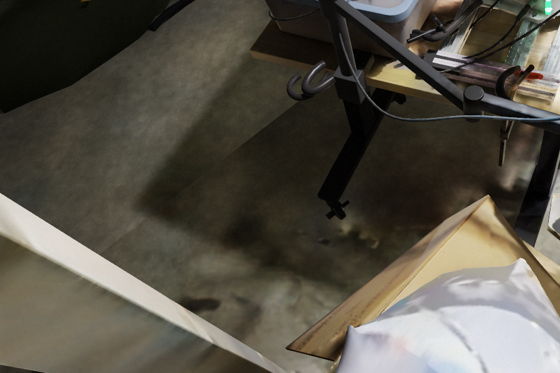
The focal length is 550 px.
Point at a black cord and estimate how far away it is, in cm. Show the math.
Pixel: (466, 12)
Endpoints: (427, 41), (483, 3)
Size in the image = √((483 - 427)² + (41 - 3)²) = 68 px
Physical size ≈ 13.8 cm
Depth = focal length · physical size / size in the image = 550 · 13.8 / 68 = 111.6 cm
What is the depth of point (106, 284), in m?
0.51
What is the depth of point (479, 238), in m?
0.87
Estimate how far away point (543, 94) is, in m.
1.08
